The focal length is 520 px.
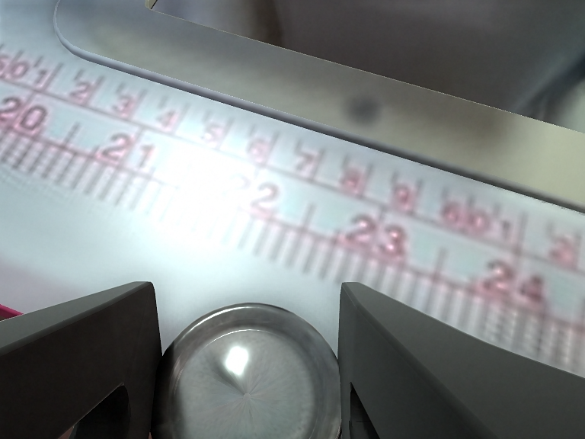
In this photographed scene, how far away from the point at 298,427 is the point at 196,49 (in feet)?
0.263

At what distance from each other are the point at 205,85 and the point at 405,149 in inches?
1.70

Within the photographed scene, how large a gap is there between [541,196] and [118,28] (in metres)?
0.094

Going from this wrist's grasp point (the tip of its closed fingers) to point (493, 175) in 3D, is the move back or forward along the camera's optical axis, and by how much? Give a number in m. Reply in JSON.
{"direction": "forward", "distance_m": 0.026}

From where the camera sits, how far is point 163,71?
110 millimetres

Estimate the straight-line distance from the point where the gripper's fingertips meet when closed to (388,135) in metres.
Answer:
0.050

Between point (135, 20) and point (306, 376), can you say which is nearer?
point (306, 376)

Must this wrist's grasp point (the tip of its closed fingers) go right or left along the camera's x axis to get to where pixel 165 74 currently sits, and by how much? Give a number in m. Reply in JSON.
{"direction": "left", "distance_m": 0.020}

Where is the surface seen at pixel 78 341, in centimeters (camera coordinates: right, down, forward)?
(-1.9, 1.1, 4.7)

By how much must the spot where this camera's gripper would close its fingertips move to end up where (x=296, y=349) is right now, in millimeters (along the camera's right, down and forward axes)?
(7, 4, 1)

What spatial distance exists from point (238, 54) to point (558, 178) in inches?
2.73

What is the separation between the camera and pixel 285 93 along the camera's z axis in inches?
4.23

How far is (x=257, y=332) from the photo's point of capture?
7.6 centimetres

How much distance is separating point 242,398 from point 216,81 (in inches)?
2.59

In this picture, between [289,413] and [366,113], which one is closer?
[289,413]

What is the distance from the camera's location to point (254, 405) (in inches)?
2.75

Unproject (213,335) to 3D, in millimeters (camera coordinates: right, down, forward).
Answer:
(-11, 17, 75)

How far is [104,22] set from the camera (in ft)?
0.378

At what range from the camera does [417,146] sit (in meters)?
0.102

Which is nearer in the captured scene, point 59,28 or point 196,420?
point 196,420

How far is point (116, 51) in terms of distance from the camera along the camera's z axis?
11.2 centimetres

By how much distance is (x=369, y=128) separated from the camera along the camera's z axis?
10.4 cm

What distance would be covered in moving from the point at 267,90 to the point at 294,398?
0.208 feet

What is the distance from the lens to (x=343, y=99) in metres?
0.107

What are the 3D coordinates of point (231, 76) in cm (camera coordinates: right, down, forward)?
(-1.3, -3.0, 10.9)
